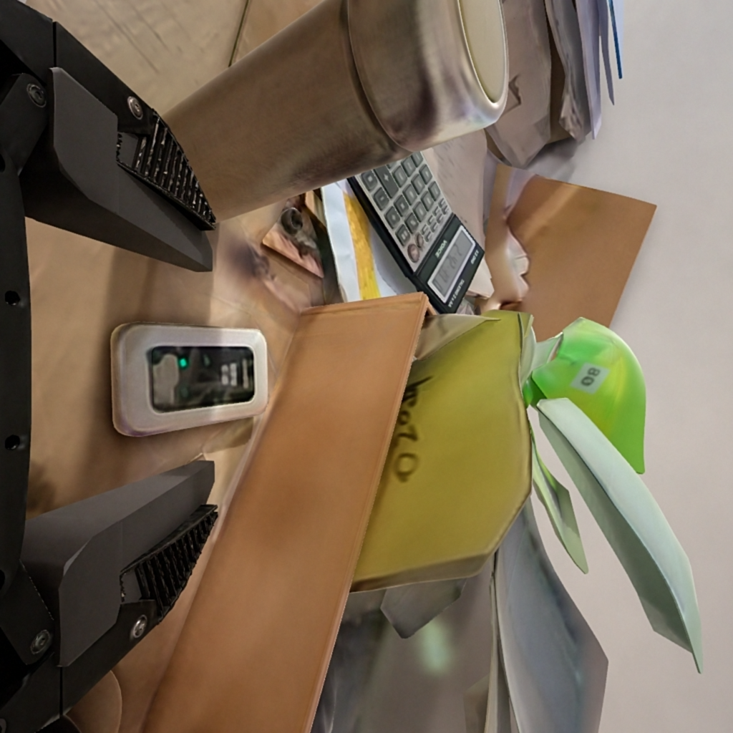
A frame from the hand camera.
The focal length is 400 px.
Which is the more distant of the olive-yellow bag at (429, 506) and the white rounded rectangular box at (230, 360)? The white rounded rectangular box
is the folder at (585, 112) further away than 100 centimetres from cam
(yes/no) No
What's the distance to the point at (381, 5) from the camera position (centimeters)? Spell it out. Twelve centimetres
Which has the larger depth value, the point at (356, 719) or the point at (123, 596)? The point at (356, 719)
Depth to the orange-brown open container at (306, 557), please. Measure in centimeters. Spell it out. Twenty-two centimetres
